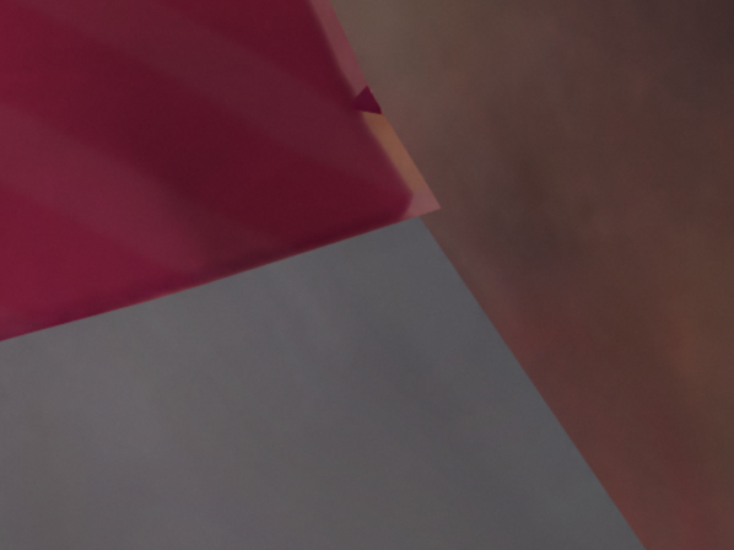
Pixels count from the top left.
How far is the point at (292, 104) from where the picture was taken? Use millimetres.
102mm

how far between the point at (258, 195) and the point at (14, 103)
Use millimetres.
21mm

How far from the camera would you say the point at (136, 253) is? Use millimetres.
93mm

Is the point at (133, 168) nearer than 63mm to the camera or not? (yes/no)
no

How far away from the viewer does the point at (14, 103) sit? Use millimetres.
91mm

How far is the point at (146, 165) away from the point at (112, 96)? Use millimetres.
6mm

